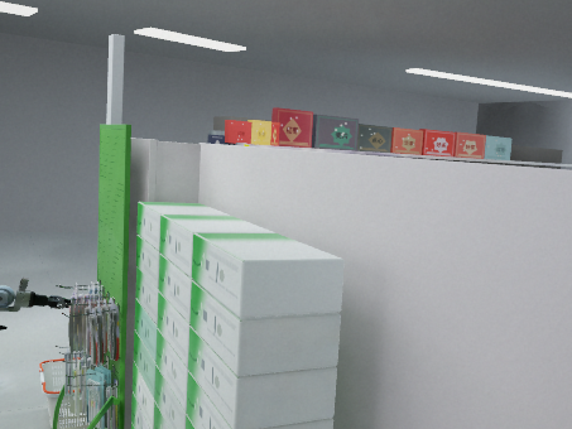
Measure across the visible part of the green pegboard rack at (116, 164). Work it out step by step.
True span ≈ 70.0 cm
Edges: (110, 297), (112, 128)
Apparent span = √((112 - 110)² + (297 - 128)²) = 169 px
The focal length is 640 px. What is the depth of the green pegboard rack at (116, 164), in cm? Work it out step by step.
Depth = focal length × true span / apparent span = 640 × 70.0 / 169 = 265.1 cm
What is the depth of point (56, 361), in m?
3.460
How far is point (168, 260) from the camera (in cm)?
195.8
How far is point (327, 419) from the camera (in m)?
1.484
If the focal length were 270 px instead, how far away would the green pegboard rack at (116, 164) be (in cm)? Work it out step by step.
Depth = focal length × true span / apparent span = 270 × 70.0 / 169 = 111.8 cm
